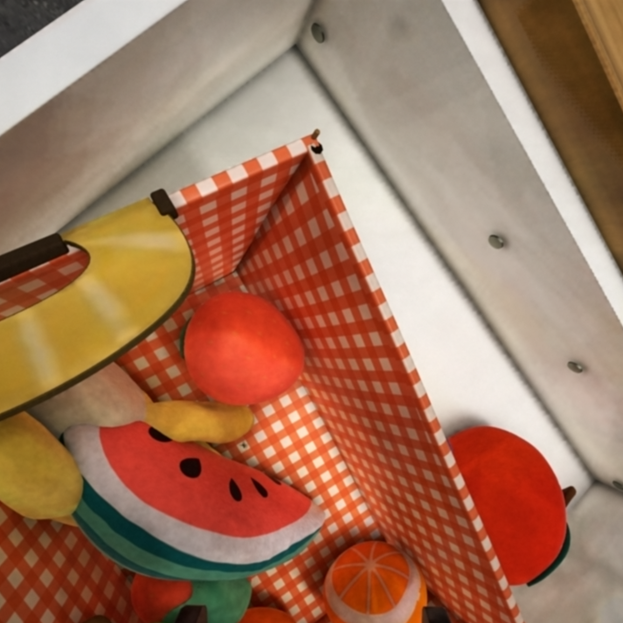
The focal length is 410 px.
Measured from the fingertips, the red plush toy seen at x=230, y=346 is 10 cm away.
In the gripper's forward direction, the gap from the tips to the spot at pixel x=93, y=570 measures 6 cm.
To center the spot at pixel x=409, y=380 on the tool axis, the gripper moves 3 cm to the right and 7 cm up.
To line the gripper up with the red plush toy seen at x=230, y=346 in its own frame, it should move 3 cm to the left and 8 cm up.
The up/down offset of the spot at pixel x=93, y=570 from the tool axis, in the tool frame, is 3 cm down.
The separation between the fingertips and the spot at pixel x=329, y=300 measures 11 cm.
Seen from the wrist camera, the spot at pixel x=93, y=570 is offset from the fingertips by 11 cm to the left.
